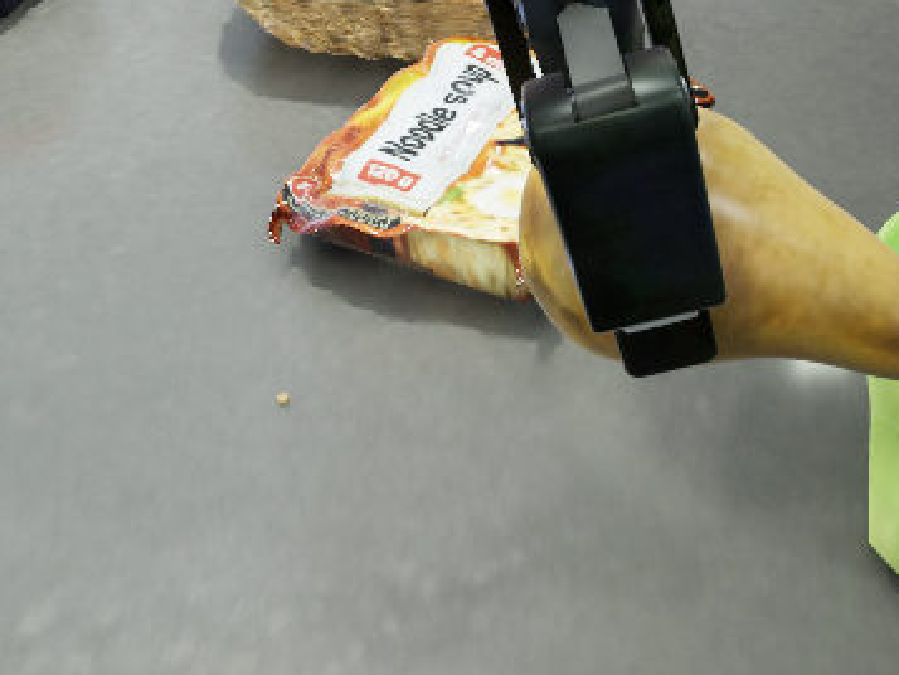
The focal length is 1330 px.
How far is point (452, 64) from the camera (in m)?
0.609
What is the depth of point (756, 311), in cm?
29.8
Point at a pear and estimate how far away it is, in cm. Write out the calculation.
Pixel: (814, 288)
Endpoints: (762, 360), (868, 229)
Size in the image = sqrt((868 - 762)**2 + (360 - 229)**2) = 169 px
Actual size ~ 3.9 cm
Depth = focal length * actual size / size in the image = 1330 * 3.9 / 169 = 30.7 cm
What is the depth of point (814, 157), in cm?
60.9
